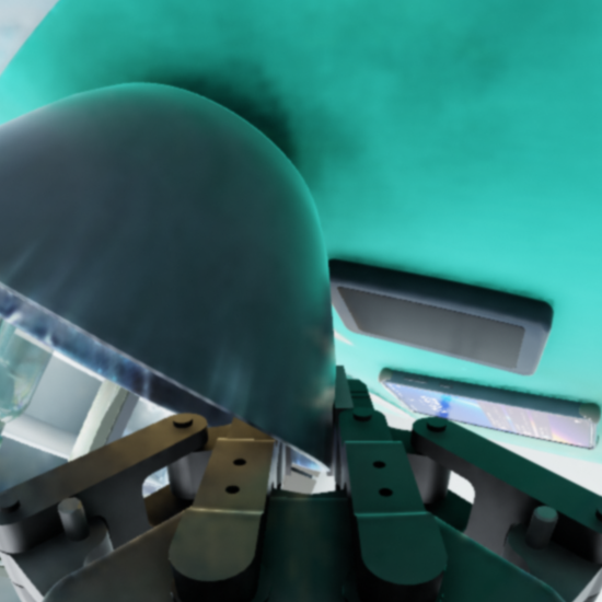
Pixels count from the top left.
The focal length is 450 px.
**Question:** quick q: the bowl at pixel x=149, y=196 under 10cm from the cam? Format: JSON
**Answer:** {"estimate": true}

**Question:** The smartphone at pixel x=436, y=394 is how far from the camera in cm? Format: JSON
**Answer:** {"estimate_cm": 31.2}

**Question:** Depth-wise, which is further back, the surface at x=290, y=46 or the surface at x=508, y=469? Format: JSON
**Answer:** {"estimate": "surface at x=290, y=46"}

**Question:** Next, the distance between the surface at x=290, y=46 and the bowl at pixel x=149, y=196. Measure in cm. Format: JSON
**Answer:** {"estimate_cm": 6.5}

